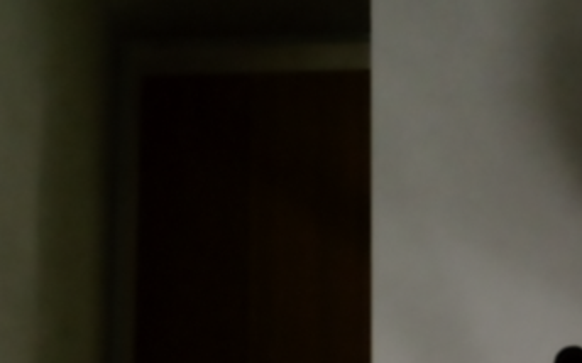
What depth does the camera see the spot at (516, 88) at, in meters?
=> It's 2.65 m away.
what is distance between the spot at (516, 88) and the spot at (188, 58)
(Unit: meters)
=> Around 0.85 m, point to point.
What is the direct line distance between the spot at (195, 93) and the spot at (521, 193), in meters?
=> Approximately 0.92 m.
Can you tell how far the spot at (188, 58) is from the camera, in meters?
=> 3.44 m from the camera.
Say which is nearer to the lens: the spot at (521, 193) or the spot at (129, 350).
=> The spot at (521, 193), it seems.
Depth comparison between the spot at (483, 61) and the spot at (195, 93): which is farther?
=> The spot at (195, 93) is further away.
Distance, the spot at (483, 61) to the spot at (129, 350), in meters?
=> ~0.82 m
